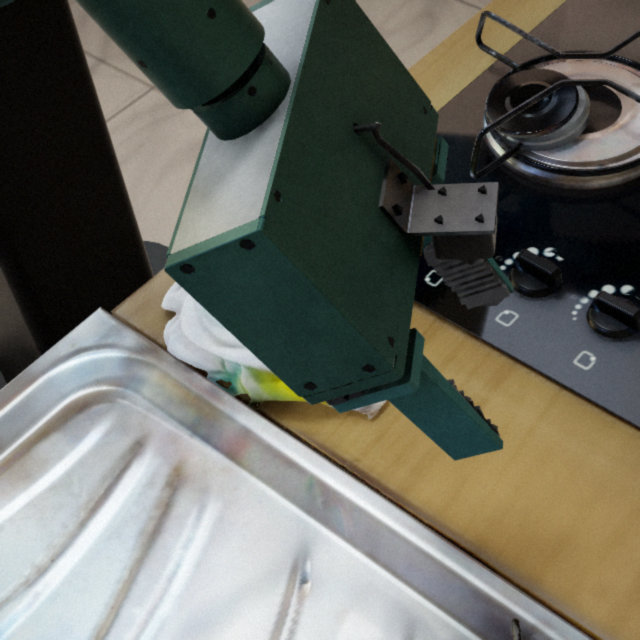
Ranking pixel (106, 241) and the stove rack at pixel (513, 153) by depth, the farther comes out as pixel (106, 241).
Measured in 3D, the distance from pixel (594, 8) to the hob knob at pixel (612, 310) is 33.8 centimetres.
Pixel (594, 8) appears at a camera distance of 94.0 centimetres.
